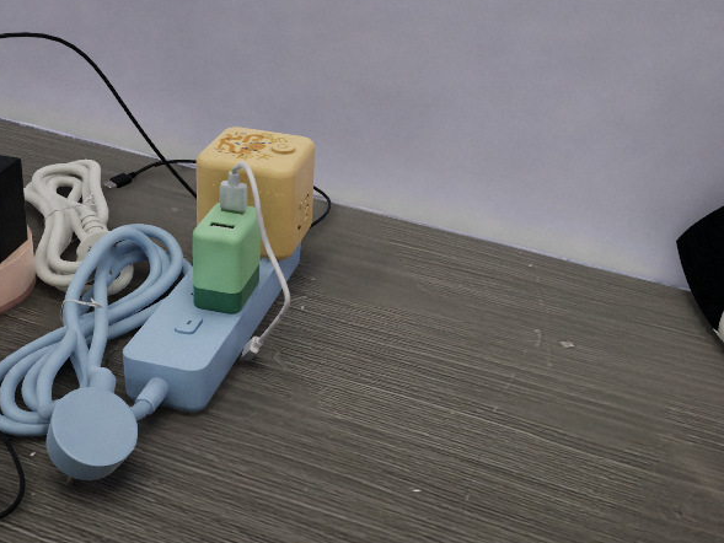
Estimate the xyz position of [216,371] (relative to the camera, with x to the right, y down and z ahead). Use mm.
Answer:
(-72, 50, 504)

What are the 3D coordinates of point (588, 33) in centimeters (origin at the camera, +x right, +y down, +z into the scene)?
(14.4, -15.2, 65.4)

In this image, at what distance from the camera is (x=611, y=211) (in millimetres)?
698

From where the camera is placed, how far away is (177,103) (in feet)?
2.643

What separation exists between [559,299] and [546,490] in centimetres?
18.5

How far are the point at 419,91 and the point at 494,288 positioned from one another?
16.6cm

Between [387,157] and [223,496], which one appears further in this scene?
[387,157]

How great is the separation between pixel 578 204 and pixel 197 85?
30.6cm

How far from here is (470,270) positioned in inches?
25.64

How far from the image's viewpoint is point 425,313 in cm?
60.0

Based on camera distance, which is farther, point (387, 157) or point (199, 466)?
point (387, 157)

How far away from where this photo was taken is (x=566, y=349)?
576 millimetres

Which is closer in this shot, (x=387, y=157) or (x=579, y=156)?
(x=579, y=156)

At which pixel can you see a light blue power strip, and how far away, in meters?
(164, 348), 0.496 meters

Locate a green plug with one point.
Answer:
(228, 227)

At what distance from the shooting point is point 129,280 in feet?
1.946

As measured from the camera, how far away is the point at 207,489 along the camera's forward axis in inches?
17.74

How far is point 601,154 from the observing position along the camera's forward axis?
68.3 centimetres

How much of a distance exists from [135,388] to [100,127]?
1.341 feet
